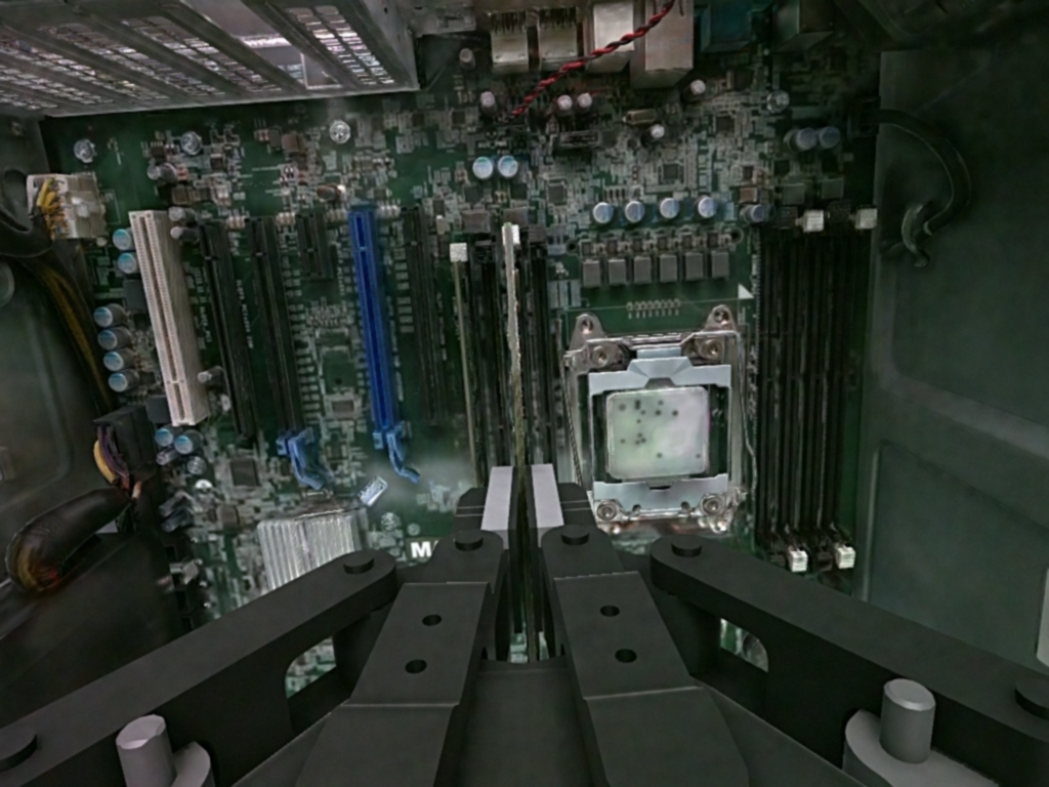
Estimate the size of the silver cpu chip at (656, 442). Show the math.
Real size ~ 4.9 cm
Edge pixels: (656, 378), (656, 487)
Size in the image = 487 - 378 = 109 px
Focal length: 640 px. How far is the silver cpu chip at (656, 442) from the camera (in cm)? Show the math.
Depth = focal length * real size / size in the image = 640 * 4.9 / 109 = 28.8 cm
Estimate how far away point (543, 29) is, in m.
0.23
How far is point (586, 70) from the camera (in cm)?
24.1
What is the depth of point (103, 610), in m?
0.23
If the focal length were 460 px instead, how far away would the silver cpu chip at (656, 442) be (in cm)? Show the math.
Depth = focal length * real size / size in the image = 460 * 4.9 / 109 = 20.7 cm
